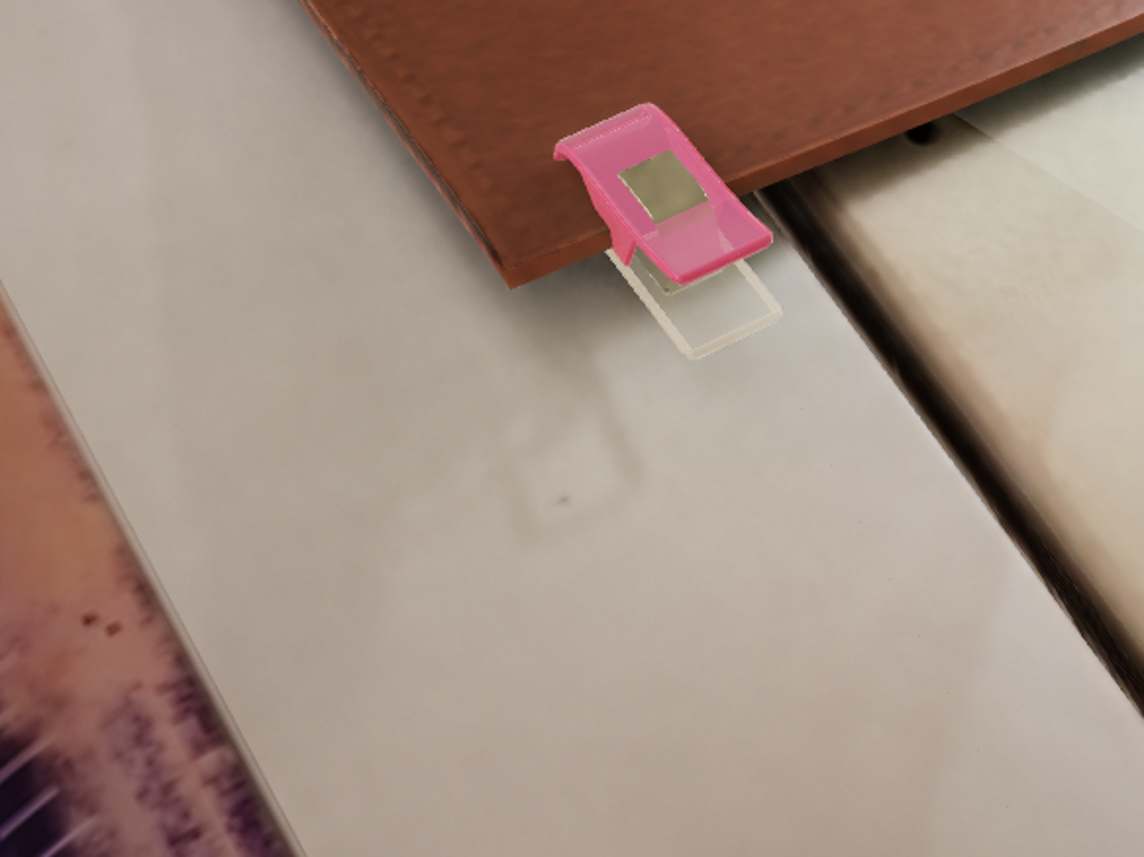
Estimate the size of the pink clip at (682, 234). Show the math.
Real size ≈ 2.7 cm
Endpoints: (598, 123), (755, 331)
Apparent size = sqrt((755 - 598)^2 + (331 - 123)^2) = 261 px
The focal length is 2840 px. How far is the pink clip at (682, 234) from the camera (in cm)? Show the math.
Distance = focal length * real size / apparent size = 2840 * 2.7 / 261 = 29.4 cm
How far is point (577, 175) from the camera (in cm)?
28.5
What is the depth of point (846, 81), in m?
0.296
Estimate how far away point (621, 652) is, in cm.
26.6
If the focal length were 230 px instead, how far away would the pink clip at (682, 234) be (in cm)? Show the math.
Distance = focal length * real size / apparent size = 230 * 2.7 / 261 = 2.4 cm
